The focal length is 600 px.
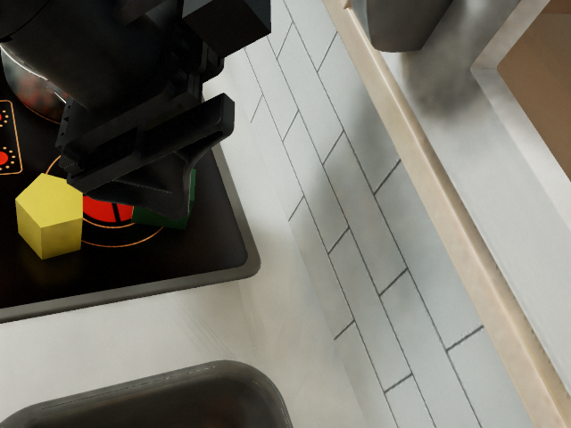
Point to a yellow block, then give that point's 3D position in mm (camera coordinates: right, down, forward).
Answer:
(49,202), at (-143, -7, 361)

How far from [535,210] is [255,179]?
14.08 inches

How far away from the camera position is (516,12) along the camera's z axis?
128mm

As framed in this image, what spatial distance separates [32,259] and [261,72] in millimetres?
222

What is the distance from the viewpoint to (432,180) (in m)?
0.154

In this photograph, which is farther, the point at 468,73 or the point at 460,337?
the point at 460,337

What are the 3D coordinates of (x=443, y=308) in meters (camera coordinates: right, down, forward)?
(0.082, 0.049, 0.308)

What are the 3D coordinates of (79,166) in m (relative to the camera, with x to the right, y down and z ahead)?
(-0.107, -0.025, 0.311)

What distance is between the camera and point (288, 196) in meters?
0.458

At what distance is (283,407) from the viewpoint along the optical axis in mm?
375

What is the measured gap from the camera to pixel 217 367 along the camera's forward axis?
37.6 cm

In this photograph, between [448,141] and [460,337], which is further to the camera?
[460,337]

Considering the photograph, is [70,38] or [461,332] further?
[461,332]

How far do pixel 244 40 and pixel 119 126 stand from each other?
0.289 feet

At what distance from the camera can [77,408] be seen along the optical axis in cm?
34.0

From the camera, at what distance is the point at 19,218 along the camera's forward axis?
0.370 metres

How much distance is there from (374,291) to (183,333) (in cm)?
12.7

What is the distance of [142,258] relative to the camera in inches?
15.94
